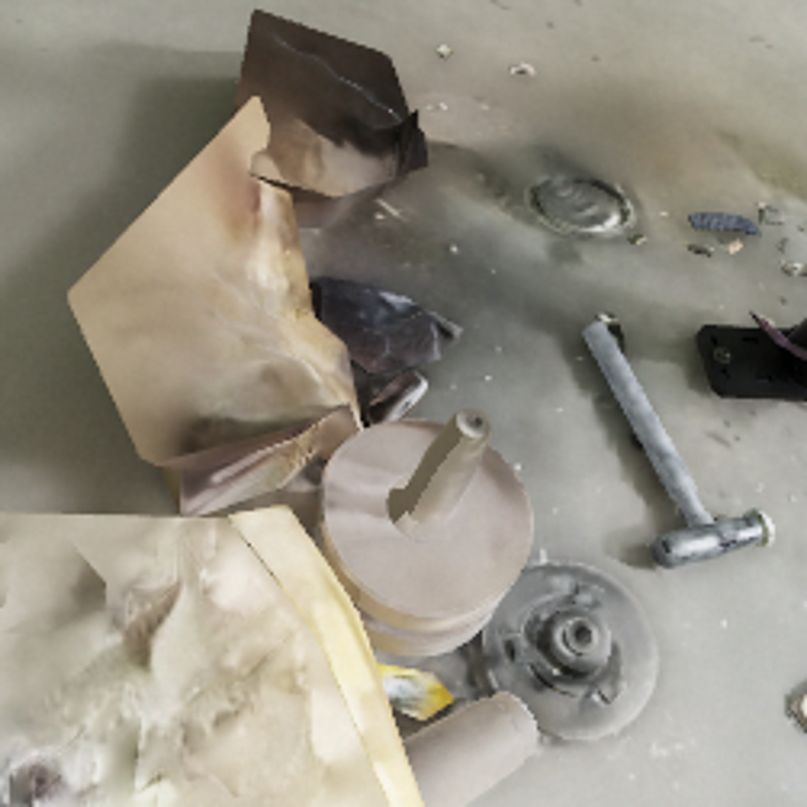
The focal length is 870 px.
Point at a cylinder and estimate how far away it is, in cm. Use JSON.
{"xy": [454, 741], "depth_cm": 51.3}
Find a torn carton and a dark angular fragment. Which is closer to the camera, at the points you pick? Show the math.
Torn carton: pixel (223, 374), depth ≈ 54.9 cm
Dark angular fragment: pixel (303, 75), depth ≈ 81.8 cm
Compare the depths: 54.9 < 81.8
Closer to the camera: torn carton
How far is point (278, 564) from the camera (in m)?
0.450
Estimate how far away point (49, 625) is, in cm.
44.0
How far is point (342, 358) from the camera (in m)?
0.638
